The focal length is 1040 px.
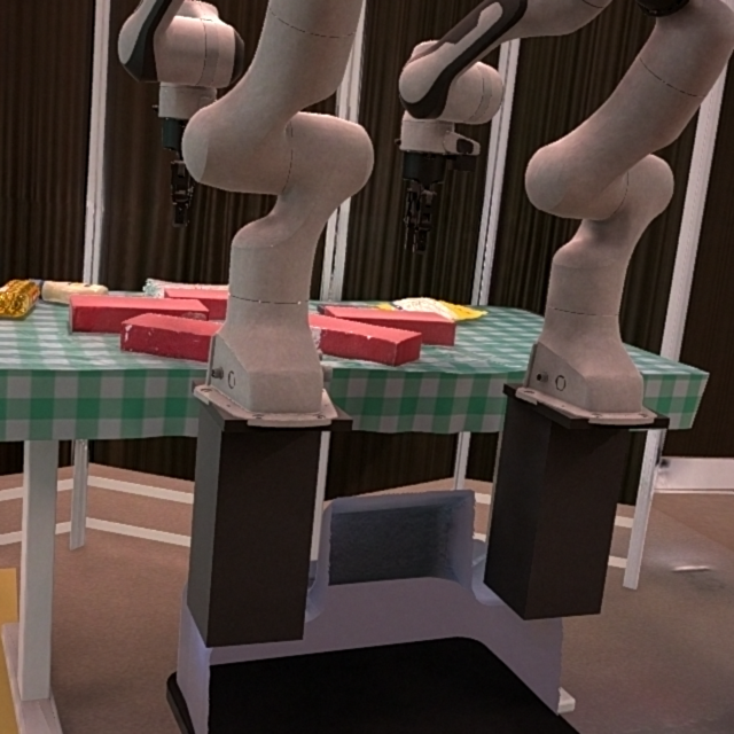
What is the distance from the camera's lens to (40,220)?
2.427 metres

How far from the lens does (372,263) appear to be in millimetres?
2484

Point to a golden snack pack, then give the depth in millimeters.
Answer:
(18,297), 1846 millimeters

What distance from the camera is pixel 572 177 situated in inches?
57.62

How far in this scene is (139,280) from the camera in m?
2.537

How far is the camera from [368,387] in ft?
5.615

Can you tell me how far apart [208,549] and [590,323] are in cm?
64.7

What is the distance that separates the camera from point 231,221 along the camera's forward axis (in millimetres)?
2452

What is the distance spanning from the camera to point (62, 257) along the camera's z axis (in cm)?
248.2

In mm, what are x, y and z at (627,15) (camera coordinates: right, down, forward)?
(637, -859, 2533)

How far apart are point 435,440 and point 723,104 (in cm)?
110.5

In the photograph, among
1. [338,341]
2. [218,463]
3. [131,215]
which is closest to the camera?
[218,463]

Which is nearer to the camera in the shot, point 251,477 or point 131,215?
point 251,477

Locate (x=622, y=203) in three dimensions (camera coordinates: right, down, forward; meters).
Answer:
(0.376, -0.241, 1.526)

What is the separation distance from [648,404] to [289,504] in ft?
2.699

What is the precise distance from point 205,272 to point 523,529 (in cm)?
118.0

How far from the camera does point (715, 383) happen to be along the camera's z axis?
271.0cm

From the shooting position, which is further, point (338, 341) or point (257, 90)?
point (338, 341)
